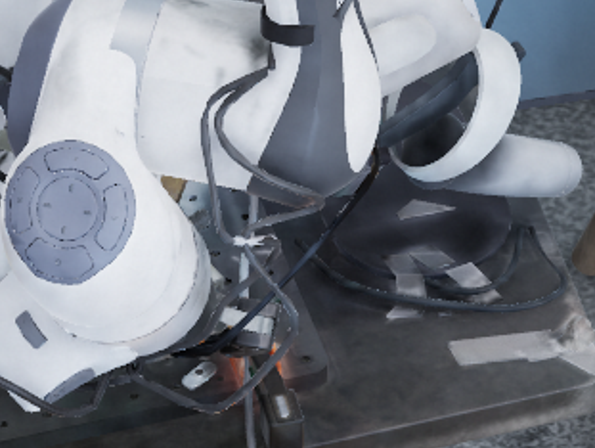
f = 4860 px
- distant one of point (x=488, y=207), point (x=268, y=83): Point (x=488, y=207).
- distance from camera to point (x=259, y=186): 8.1 feet.
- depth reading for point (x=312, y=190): 8.1 feet.
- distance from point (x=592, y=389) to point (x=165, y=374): 0.8 feet.
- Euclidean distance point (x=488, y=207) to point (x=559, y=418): 0.5 feet.
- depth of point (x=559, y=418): 9.1 feet.
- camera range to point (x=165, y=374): 9.1 feet.
